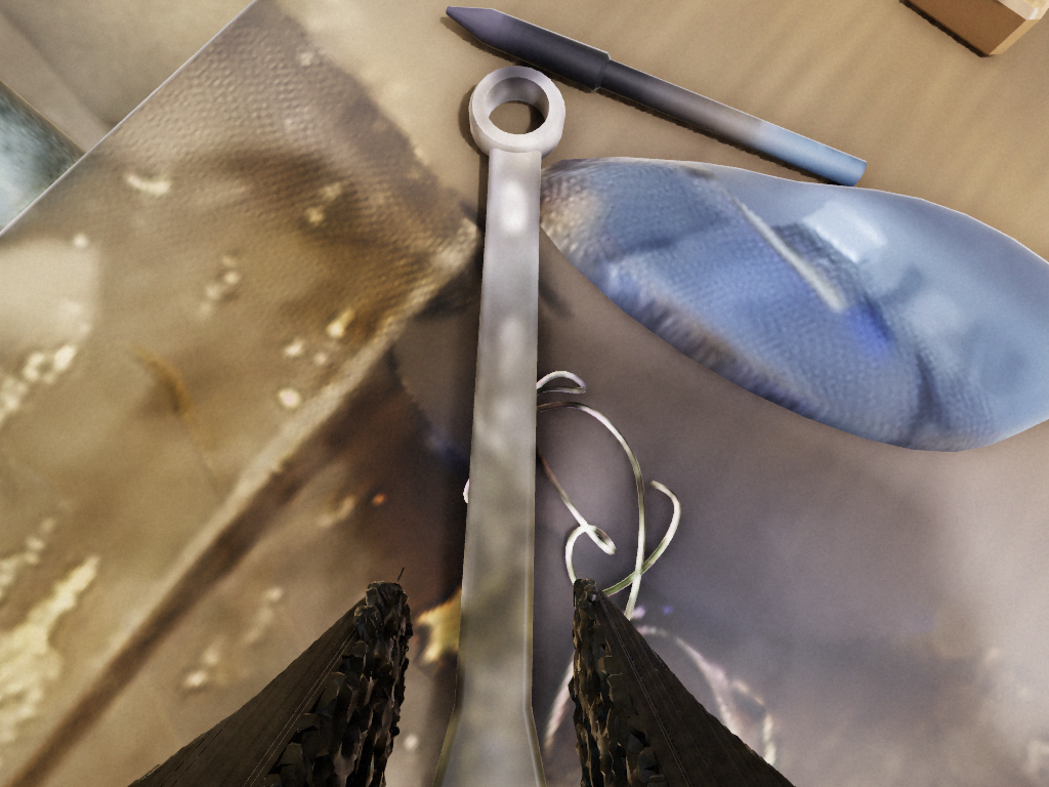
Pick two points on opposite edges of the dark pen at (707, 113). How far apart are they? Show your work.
True span ≈ 12.5 cm
Endpoints: (446, 9), (861, 175)
Span in the image = √((861 − 446)² + (175 − 9)²) = 447 px
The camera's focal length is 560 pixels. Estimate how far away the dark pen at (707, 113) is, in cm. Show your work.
Depth = focal length × true span / span in the image = 560 × 12.5 / 447 = 15.7 cm
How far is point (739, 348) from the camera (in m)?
0.141
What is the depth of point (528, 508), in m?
0.134
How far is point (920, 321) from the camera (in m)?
0.142
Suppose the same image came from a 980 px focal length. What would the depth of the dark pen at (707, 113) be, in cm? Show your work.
Depth = focal length × true span / span in the image = 980 × 12.5 / 447 = 27.4 cm
